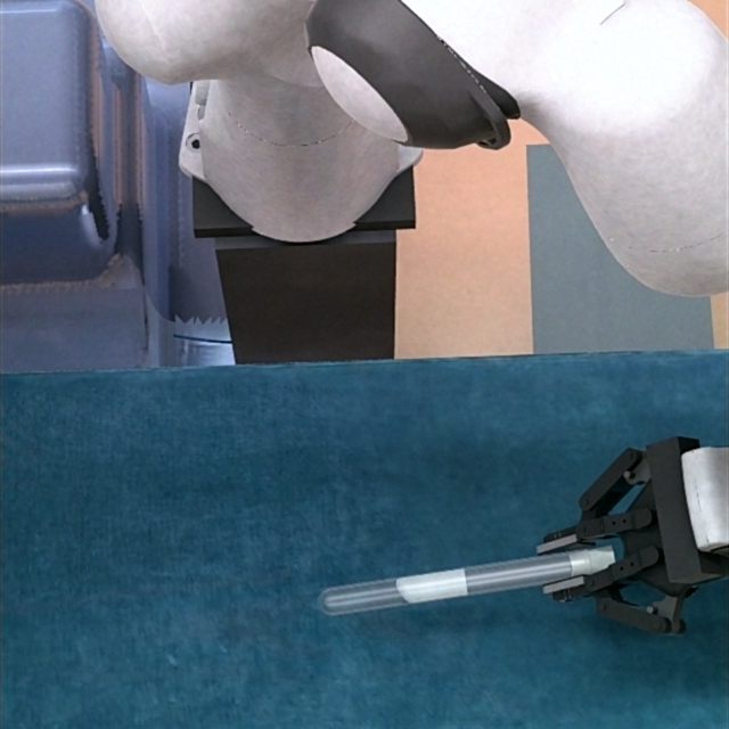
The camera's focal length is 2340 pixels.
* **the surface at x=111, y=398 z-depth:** 1.8 m
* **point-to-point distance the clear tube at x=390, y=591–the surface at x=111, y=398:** 0.3 m
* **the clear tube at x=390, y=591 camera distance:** 1.6 m
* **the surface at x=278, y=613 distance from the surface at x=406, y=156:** 0.4 m
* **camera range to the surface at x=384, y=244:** 1.8 m
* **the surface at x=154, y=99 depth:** 2.2 m
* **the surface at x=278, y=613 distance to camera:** 1.7 m
